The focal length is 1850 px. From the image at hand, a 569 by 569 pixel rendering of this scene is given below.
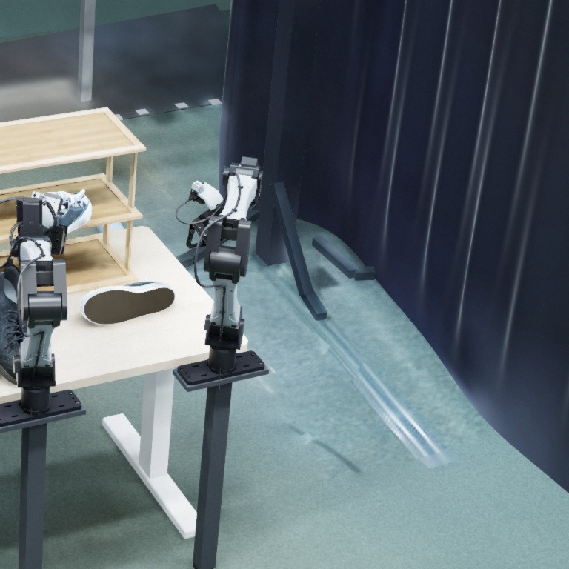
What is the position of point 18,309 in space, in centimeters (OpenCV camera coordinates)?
(-53.8, 5.0, 374.2)

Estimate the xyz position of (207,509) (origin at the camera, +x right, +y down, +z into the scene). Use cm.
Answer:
(-18.7, 54.3, 447.4)

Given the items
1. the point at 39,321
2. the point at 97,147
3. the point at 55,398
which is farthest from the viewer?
the point at 97,147

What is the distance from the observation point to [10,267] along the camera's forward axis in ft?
13.844

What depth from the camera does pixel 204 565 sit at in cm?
456.9

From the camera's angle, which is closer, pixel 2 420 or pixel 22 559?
pixel 2 420

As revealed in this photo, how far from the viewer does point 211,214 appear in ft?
14.047

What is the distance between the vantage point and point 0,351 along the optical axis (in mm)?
4181

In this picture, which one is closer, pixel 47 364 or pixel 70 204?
pixel 47 364

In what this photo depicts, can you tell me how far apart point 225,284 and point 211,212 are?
11.03 inches

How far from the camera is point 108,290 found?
4403 millimetres

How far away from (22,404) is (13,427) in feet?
0.186

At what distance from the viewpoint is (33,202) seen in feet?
13.296

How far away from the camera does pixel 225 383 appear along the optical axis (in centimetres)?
426.7

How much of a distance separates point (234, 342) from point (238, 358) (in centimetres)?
8.7

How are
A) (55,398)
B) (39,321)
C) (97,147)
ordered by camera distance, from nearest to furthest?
(39,321)
(55,398)
(97,147)

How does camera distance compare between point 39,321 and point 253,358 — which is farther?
point 253,358

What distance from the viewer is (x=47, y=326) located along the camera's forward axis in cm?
384.7

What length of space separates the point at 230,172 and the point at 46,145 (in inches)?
20.22

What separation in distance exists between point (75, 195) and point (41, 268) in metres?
0.525

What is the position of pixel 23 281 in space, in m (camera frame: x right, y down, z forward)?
(-0.535, -0.005, 3.791)

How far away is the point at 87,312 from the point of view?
14.413 ft

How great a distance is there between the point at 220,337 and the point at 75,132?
2.134 ft
